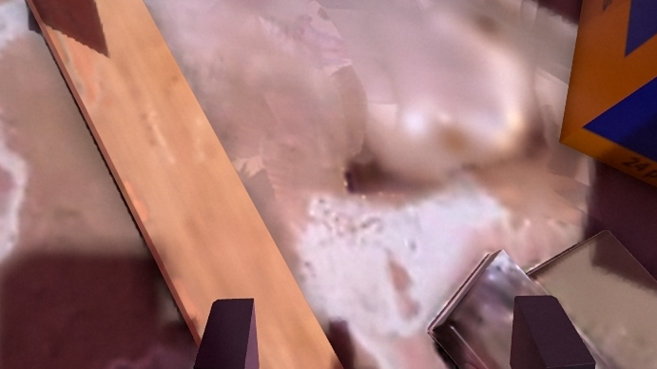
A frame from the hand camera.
Which side would I find point (100, 82) on relative to my fingers, left or right?
Left
Would the gripper still be short of point (100, 82) after advancing 8 centimetres in the direction it points?
Yes
